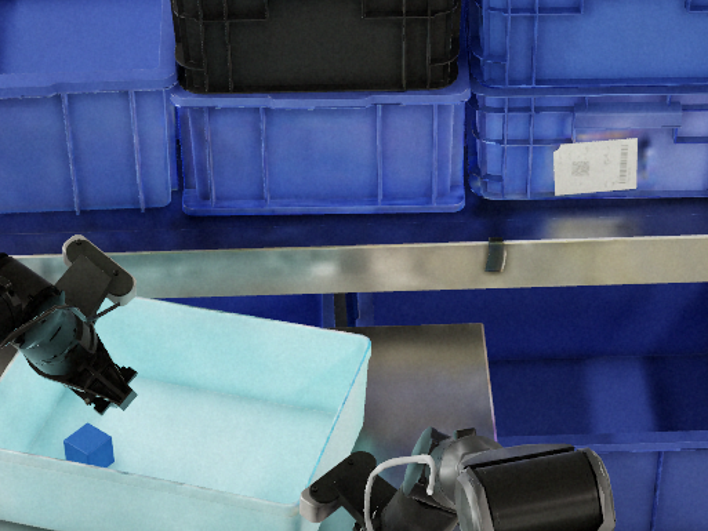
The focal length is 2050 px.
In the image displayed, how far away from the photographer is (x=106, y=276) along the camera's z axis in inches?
70.49

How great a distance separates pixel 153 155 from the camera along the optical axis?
210.3 cm

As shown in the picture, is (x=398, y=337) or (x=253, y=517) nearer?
(x=253, y=517)

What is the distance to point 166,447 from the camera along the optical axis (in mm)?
2000

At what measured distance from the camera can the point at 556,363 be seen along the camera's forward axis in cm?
270.5

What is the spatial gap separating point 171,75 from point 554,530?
2.706 ft

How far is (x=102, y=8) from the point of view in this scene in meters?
2.45

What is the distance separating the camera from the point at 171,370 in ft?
6.77

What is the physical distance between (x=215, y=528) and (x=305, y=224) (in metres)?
0.40

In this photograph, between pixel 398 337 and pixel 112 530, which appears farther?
pixel 398 337

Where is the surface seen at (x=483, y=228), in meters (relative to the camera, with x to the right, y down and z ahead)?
(0.134, -0.038, 2.111)

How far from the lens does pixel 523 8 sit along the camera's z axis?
2.01m

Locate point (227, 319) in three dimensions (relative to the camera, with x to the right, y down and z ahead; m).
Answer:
(-0.124, 0.053, 2.006)

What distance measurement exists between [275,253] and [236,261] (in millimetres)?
41

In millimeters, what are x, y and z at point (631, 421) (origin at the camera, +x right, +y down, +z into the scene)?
(354, 199, 2613)

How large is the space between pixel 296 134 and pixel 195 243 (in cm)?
15.2

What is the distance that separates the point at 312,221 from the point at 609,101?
32.9 centimetres

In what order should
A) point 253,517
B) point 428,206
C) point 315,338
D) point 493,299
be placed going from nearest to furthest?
point 253,517, point 315,338, point 428,206, point 493,299

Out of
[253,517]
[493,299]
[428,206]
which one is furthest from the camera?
[493,299]

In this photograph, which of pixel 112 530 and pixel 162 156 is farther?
pixel 162 156

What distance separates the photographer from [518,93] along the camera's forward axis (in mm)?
2057

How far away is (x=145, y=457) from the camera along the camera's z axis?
1.99 metres

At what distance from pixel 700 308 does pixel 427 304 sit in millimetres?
358
